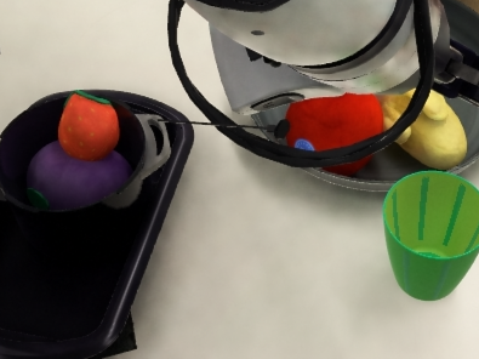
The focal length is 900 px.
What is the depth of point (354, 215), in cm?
74.4
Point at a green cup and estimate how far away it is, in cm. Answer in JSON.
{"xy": [446, 224], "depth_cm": 70.0}
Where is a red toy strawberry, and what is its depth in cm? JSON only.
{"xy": [79, 129], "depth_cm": 68.7}
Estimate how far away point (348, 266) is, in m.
0.710
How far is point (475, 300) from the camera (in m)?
0.690
